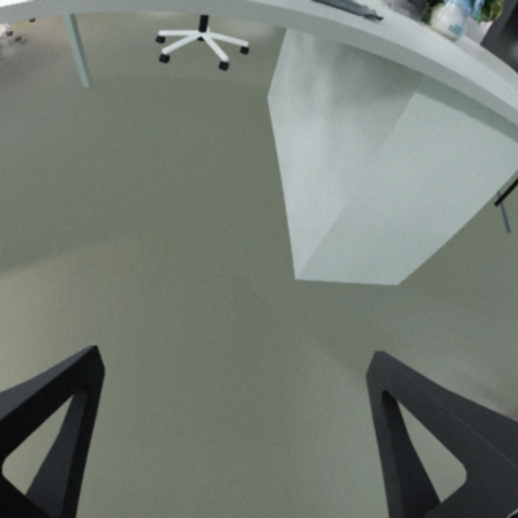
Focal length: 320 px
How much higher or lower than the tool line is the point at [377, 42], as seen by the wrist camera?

18 centimetres up.

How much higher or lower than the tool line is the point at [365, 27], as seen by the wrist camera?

21 centimetres up.

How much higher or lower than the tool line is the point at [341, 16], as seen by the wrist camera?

22 centimetres up.

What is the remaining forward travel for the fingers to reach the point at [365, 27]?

33 centimetres.

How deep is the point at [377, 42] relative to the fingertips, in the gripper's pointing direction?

31 centimetres.

